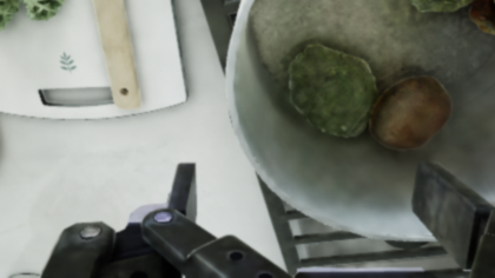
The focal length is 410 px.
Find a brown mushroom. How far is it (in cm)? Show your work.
Location: (414, 123)
Opposite edges: (380, 143), (440, 83)
Apparent span = sqrt((440 - 380)^2 + (143 - 83)^2) = 85 px
Physical span ≈ 5.4 cm
Depth = focal length * physical span / apparent span = 410 * 5.4 / 85 = 26.0 cm
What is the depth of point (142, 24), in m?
0.350
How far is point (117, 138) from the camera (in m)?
0.429
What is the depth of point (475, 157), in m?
0.267
